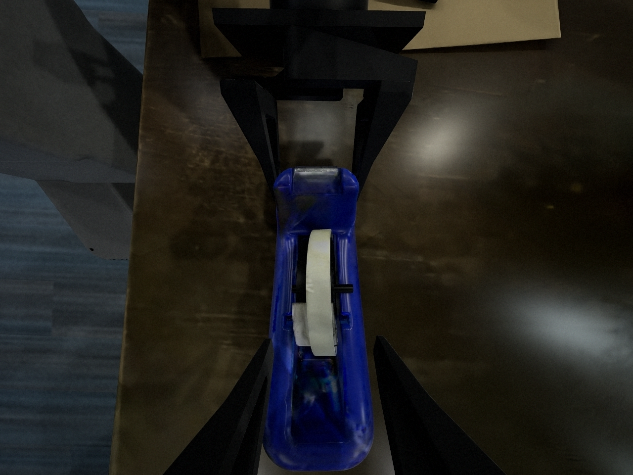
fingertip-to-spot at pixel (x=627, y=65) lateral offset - right by 342 mm
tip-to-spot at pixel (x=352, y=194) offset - right by 18 mm, then up by 58 mm, then forward by 58 mm
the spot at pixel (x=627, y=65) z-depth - 230 mm
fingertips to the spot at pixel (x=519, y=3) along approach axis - 254 mm
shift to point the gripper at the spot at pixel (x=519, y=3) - right by 213 mm, then up by 202 mm
